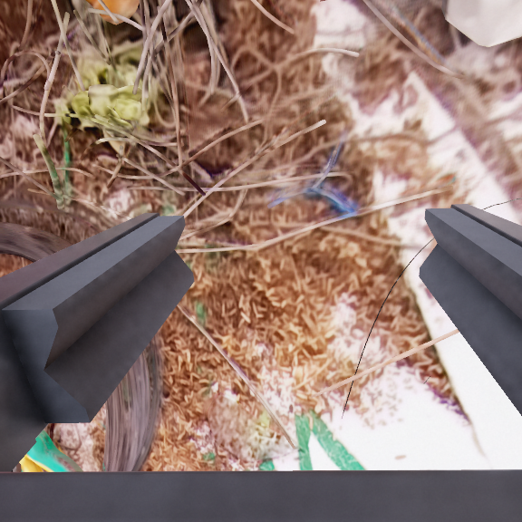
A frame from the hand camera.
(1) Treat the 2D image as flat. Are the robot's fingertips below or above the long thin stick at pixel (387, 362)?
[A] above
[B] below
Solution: A
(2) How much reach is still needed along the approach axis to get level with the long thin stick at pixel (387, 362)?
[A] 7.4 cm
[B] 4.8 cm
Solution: A
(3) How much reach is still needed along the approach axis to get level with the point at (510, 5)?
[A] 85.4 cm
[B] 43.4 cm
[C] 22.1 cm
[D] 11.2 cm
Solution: D
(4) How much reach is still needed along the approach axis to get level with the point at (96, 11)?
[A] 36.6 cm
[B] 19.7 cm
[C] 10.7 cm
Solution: B
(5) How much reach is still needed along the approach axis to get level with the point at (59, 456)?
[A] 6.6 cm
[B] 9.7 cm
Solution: B
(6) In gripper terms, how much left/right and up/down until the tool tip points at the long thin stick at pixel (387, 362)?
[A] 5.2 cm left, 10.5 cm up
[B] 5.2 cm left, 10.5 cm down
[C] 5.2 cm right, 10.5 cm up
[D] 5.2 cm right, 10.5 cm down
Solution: D
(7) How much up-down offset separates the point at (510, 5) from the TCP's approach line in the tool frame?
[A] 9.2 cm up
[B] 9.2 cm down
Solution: A
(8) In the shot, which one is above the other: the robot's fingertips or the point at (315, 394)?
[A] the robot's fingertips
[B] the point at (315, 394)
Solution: A
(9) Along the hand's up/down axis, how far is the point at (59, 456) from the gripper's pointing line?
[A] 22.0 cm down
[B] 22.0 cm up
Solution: A
